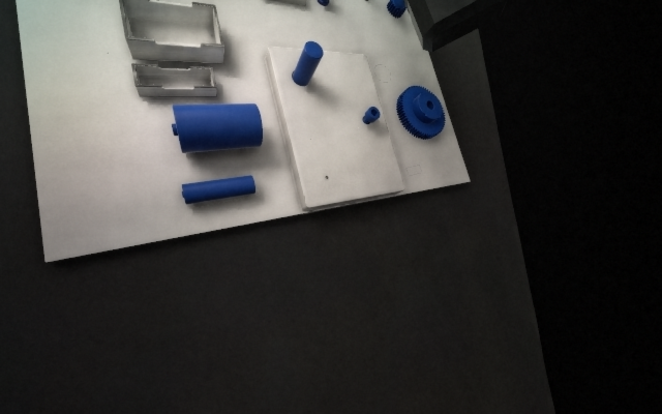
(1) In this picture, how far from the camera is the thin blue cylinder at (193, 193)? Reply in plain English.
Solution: 193 mm from the camera.
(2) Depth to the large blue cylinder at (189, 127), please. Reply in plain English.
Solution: About 185 mm from the camera.
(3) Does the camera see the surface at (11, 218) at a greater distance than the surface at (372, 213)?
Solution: No
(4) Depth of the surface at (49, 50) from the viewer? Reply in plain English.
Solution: Around 190 mm.
